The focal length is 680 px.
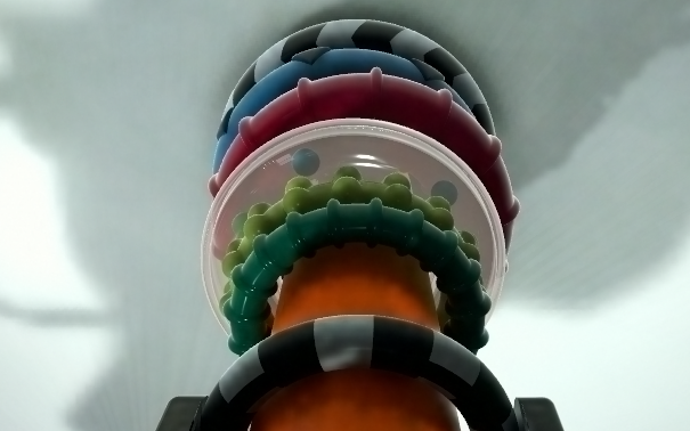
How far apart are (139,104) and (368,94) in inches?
4.67

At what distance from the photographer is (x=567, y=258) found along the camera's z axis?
288mm

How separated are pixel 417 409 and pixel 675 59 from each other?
20.3cm

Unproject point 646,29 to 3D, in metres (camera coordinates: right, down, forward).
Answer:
(0.112, -0.069, 0.249)

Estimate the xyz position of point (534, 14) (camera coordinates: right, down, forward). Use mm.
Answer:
(69, -74, 248)

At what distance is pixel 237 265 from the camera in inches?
6.44

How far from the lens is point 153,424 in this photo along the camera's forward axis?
332 millimetres

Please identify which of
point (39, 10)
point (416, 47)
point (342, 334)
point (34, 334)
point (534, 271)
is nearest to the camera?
point (342, 334)

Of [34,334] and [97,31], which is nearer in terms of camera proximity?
[97,31]

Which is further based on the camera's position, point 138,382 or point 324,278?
point 138,382

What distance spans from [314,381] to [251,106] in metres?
0.122

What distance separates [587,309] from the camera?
298mm

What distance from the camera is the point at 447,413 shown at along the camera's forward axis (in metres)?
0.117

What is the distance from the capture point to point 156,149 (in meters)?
0.274

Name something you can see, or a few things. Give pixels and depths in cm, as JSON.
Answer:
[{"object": "green ring", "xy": [413, 238], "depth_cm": 14.8}]

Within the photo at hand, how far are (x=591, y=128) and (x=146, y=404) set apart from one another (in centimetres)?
23.6

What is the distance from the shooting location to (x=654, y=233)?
0.926 ft

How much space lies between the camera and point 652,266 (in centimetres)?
28.9
